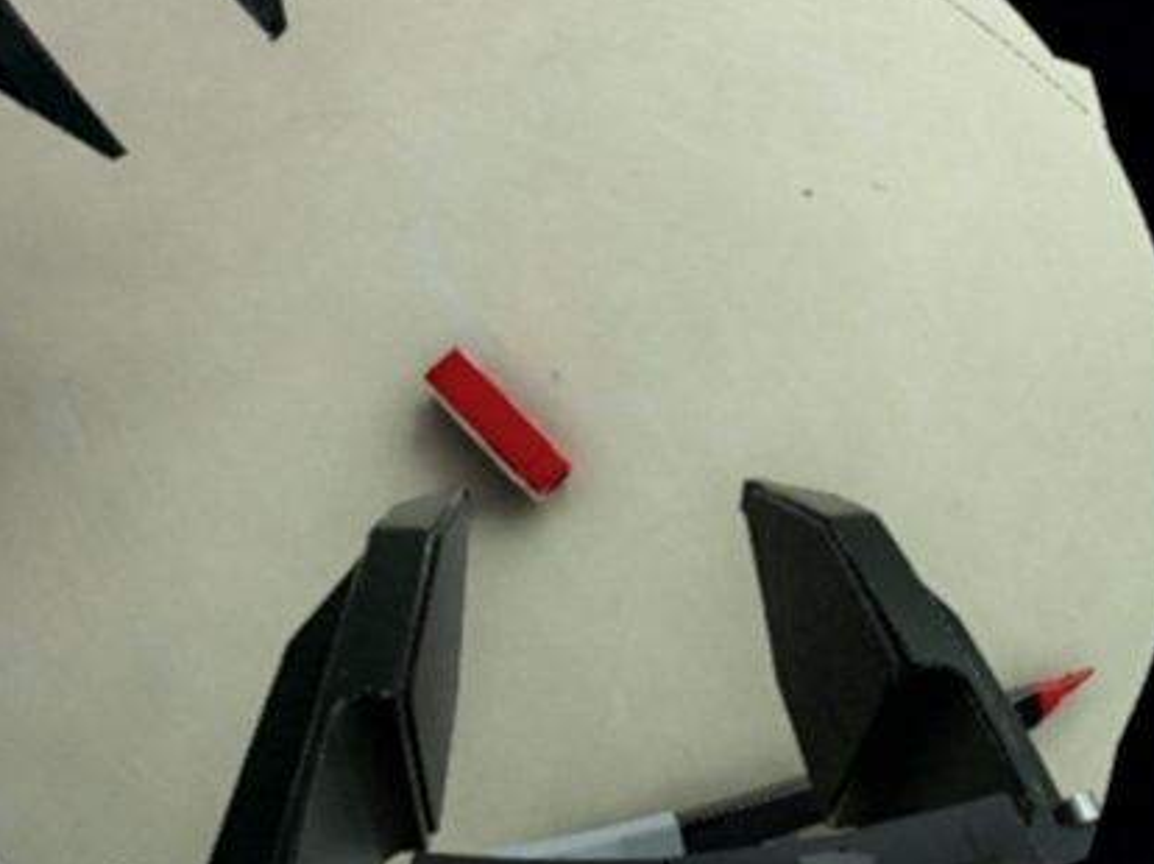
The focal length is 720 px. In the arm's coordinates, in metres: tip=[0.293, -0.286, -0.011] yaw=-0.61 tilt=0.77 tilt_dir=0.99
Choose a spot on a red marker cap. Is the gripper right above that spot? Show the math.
Red marker cap: pixel (531, 461)
Spot straight below the gripper: (595, 531)
Offset right in the picture ≈ -0.013 m
Offset up in the picture ≈ 0.013 m
Picture right, in the arm's axes = (cos(yaw), sin(yaw)) = (cos(-0.61), sin(-0.61)) = (0.820, -0.573)
Picture up, in the arm's axes = (-sin(yaw), cos(yaw)) = (0.573, 0.820)
Move = offset right * picture right + offset up * picture up = -0.013 * (0.820, -0.573) + 0.013 * (0.573, 0.820) = (-0.003, 0.018) m
New position = tip + move = (0.293, -0.286) + (-0.003, 0.018) = (0.290, -0.268) m
Length of the move = sqrt((-0.003)^2 + 0.018^2) = 0.018 m
Lined up (within 0.02 m)? 0.018 < 0.02, so yes
